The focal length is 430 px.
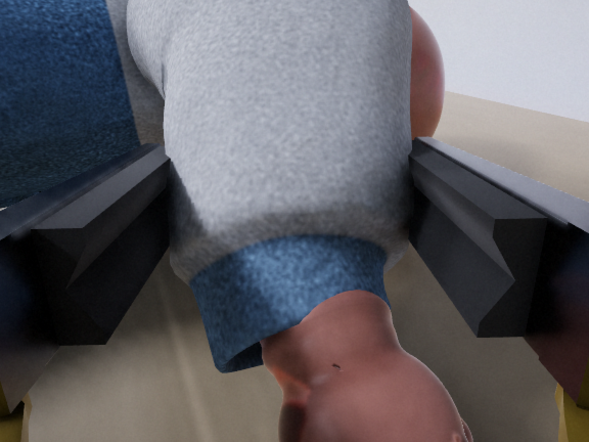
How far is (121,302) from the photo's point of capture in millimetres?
75

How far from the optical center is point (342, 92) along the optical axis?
0.317 feet

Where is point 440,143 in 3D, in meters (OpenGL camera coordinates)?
(0.038, 0.020, -0.114)

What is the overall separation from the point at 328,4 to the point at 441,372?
12.4 centimetres

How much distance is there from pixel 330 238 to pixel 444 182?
0.027 m

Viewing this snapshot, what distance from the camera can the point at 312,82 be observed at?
3.83 inches

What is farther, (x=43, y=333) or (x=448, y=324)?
(x=448, y=324)

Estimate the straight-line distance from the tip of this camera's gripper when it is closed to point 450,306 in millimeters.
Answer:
100

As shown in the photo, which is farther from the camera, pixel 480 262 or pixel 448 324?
pixel 448 324

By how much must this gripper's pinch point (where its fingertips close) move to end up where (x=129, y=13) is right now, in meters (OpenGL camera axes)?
(-0.055, 0.057, -0.014)

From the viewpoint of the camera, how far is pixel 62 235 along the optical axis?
0.061m

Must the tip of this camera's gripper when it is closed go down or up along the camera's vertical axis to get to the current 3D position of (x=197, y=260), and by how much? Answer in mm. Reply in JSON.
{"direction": "down", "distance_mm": 24}

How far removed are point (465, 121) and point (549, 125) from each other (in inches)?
2.87

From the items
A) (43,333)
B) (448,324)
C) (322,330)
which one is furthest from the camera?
(448,324)

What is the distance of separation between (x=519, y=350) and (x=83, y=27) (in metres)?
0.192

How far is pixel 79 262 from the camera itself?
63 mm

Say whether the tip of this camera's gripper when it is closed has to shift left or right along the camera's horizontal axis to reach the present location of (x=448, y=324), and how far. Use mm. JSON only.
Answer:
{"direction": "right", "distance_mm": 64}

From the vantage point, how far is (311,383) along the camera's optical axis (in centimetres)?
8.3

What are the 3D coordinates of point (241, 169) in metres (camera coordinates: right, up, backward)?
(-0.011, 0.011, -0.092)

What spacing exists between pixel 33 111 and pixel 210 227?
0.090 metres

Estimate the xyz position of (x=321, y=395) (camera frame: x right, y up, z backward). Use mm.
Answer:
(5, -33, -80)

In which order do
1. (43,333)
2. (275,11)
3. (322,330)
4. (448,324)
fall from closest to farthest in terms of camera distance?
(43,333)
(322,330)
(275,11)
(448,324)

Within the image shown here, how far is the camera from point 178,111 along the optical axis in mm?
107

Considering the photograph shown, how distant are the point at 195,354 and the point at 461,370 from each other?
0.322 feet

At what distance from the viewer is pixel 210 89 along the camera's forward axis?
103 mm

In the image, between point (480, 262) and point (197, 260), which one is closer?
point (480, 262)

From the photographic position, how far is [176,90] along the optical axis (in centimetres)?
10.9
